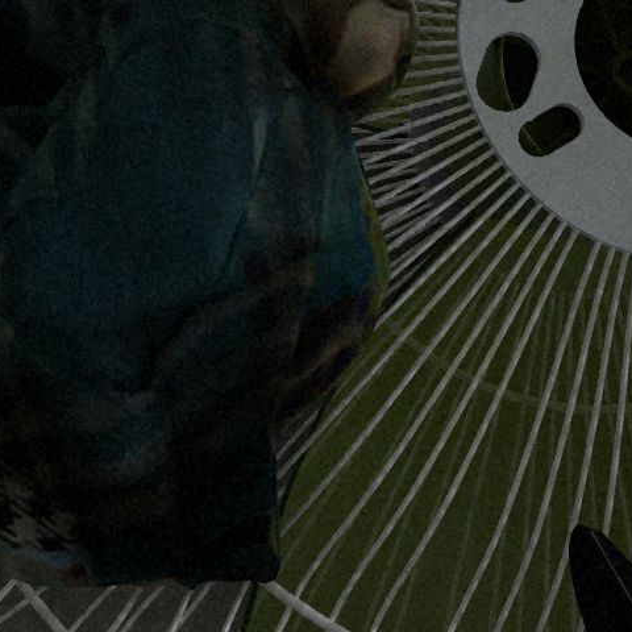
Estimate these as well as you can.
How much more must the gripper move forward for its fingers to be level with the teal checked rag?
~0.071 m
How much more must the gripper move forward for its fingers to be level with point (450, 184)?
~0.147 m
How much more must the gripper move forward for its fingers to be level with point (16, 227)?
~0.077 m
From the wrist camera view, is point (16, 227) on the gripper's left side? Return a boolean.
true
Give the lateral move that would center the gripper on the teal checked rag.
0.007 m to the left
